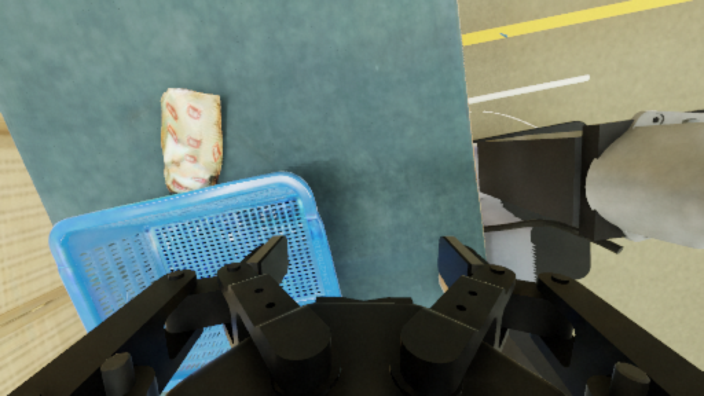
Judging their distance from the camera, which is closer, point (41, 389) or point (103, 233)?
point (41, 389)

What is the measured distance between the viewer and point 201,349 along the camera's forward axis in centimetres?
39.5

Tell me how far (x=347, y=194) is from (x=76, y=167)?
1.461ft

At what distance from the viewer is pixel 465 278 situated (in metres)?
0.079

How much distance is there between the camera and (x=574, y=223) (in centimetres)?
39.8

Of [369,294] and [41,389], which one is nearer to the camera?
[41,389]

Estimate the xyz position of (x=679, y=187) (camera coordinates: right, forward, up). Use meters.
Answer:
(0.352, 0.268, 0.011)

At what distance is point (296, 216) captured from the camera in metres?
0.405

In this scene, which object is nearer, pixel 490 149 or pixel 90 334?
pixel 90 334

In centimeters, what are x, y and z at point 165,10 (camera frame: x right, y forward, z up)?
(-26.7, 35.7, 26.9)

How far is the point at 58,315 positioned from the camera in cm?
79.3

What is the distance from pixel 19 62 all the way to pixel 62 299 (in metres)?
0.799

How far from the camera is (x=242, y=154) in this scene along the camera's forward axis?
1.293 ft

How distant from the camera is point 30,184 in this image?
0.674 m

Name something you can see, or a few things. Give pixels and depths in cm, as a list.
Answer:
- food package (201, 143): 36.6 cm
- blue basket (72, 234): 32.5 cm

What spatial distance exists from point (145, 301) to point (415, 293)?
0.416m

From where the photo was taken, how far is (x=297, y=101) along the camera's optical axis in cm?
37.5
